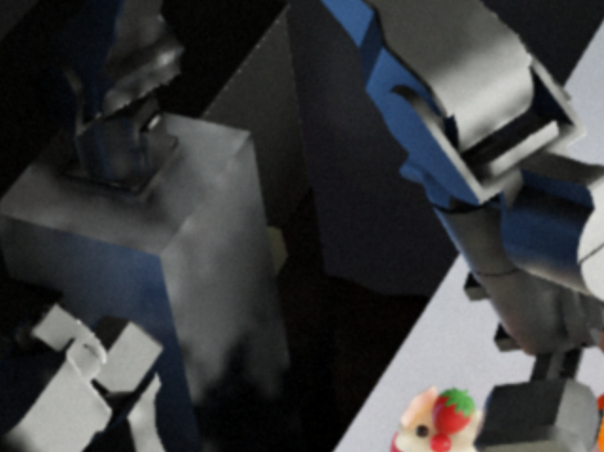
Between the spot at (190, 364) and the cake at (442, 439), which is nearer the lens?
The cake at (442, 439)
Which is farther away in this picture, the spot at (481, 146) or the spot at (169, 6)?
The spot at (169, 6)
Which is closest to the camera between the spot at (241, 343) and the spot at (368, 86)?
The spot at (368, 86)
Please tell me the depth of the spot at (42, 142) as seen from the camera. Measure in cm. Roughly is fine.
Around 160 cm
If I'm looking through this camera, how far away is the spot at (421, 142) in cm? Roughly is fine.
Around 101 cm
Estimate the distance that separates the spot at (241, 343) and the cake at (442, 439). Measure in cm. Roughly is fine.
Around 41 cm
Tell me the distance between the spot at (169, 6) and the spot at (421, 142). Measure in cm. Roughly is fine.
Around 75 cm
